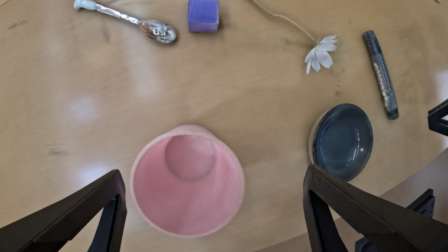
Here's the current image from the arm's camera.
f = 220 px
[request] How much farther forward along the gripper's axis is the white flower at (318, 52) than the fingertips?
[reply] 16 cm
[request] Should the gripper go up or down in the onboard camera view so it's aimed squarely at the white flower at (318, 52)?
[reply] up
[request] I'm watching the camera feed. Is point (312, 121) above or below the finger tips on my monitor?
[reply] above
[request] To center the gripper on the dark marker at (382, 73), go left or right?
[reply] right
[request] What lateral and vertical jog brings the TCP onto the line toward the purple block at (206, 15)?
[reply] left: 0 cm, up: 7 cm
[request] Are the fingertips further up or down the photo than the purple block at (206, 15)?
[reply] down
